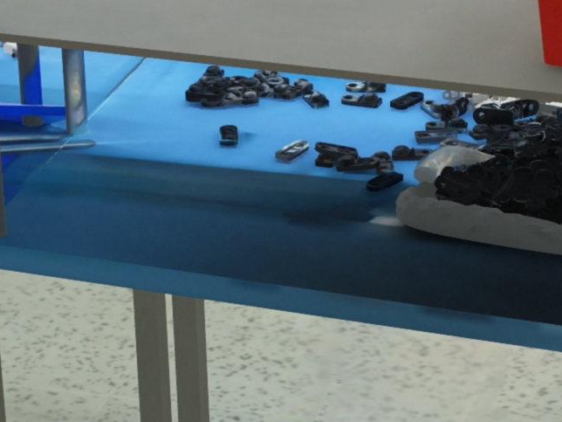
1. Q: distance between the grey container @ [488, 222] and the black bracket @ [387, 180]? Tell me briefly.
About 0.5 feet, straight-line.
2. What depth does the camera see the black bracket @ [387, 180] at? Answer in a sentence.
Its depth is about 7.5 feet.
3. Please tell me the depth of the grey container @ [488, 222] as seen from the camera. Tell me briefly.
Looks like 7.0 feet.
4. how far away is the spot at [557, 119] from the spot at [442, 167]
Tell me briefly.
Around 0.4 feet, point to point.
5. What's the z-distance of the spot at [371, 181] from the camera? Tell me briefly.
7.5 feet or so.
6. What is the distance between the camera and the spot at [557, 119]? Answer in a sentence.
I'd say 7.5 feet.
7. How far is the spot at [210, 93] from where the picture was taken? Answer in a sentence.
It's about 8.2 feet away.
